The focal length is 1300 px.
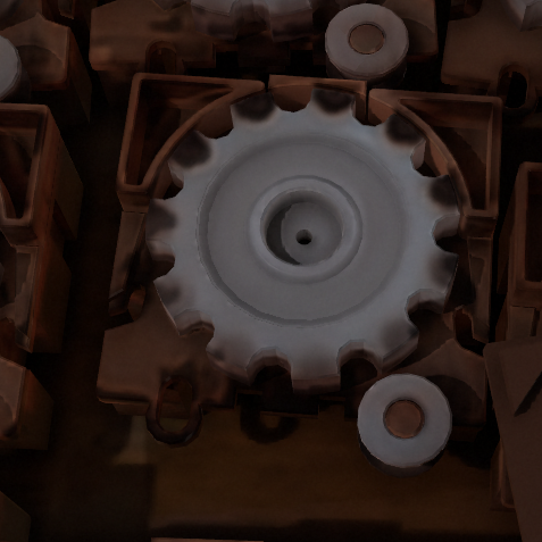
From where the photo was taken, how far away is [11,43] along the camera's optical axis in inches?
8.05

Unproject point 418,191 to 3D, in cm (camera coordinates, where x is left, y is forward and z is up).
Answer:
(-2.2, 19.1, 1.2)

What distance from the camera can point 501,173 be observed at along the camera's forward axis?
0.734 ft

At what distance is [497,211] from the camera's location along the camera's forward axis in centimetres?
19.0

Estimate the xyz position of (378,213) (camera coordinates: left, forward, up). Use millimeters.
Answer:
(-16, 192, 9)

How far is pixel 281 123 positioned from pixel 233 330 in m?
0.033

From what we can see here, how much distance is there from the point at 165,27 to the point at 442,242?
2.30 inches

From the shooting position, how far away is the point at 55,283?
20.9 centimetres

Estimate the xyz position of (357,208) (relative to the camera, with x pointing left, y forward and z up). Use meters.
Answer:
(-0.013, 0.192, 0.009)

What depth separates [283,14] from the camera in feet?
0.669

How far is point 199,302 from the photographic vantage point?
18.7 centimetres

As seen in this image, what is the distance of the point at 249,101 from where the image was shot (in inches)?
7.81

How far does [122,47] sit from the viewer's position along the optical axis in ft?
0.698

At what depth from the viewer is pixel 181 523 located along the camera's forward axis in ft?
0.673
